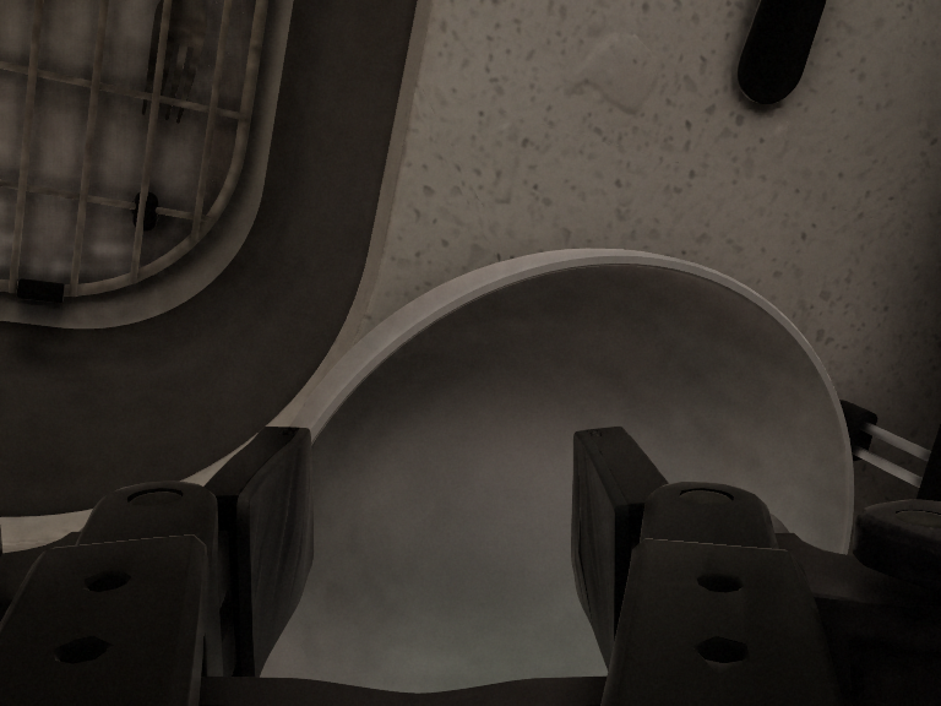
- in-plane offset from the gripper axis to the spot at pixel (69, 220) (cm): left by 20.1, then up by 4.2
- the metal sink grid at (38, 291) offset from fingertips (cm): left by 20.9, then up by 0.7, then forward by 29.9
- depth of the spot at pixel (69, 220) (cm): 44.3
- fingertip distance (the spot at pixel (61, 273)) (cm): 37.8
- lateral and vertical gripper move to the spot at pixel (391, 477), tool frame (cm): left by 2.1, then down by 3.8
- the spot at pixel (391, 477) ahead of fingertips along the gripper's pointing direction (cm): 13.5
